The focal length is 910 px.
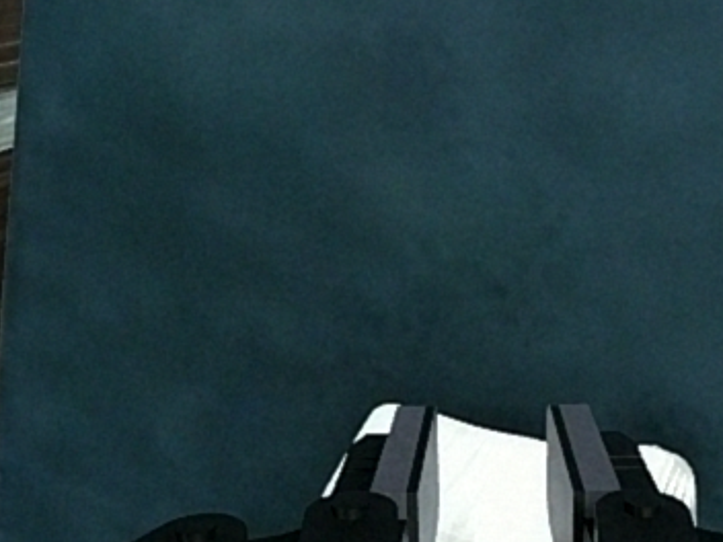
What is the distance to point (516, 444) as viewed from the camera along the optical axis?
23.0 cm

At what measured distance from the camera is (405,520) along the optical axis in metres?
0.123

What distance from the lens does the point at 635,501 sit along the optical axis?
11.0 cm

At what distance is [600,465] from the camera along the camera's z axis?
12.7 centimetres

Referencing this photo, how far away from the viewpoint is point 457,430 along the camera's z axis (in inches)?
9.26

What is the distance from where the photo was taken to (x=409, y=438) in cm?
14.1

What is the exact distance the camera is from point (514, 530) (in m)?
0.201

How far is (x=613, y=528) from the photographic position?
107mm
